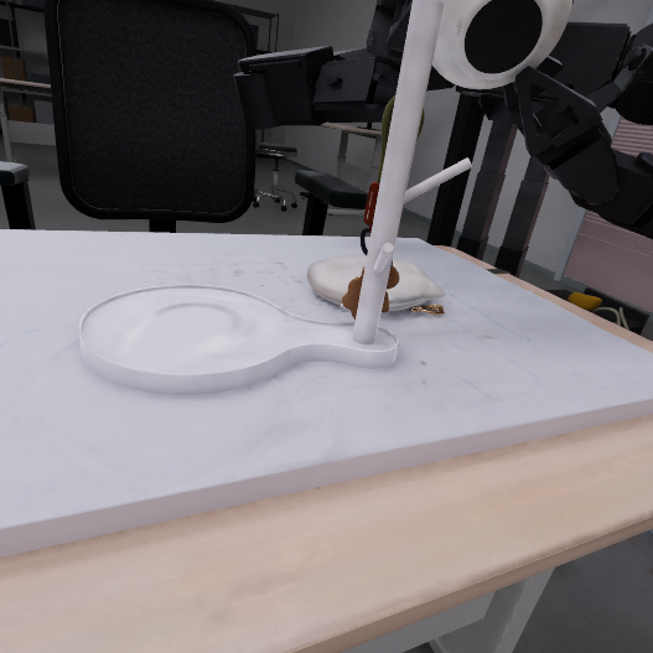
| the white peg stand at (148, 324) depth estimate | 36.7 cm |
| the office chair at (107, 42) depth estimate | 105.8 cm |
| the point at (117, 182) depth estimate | 114.4 cm |
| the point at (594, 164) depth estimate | 51.0 cm |
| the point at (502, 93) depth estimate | 83.8 cm |
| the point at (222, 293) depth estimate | 44.7 cm |
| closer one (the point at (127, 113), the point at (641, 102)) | The point at (641, 102) |
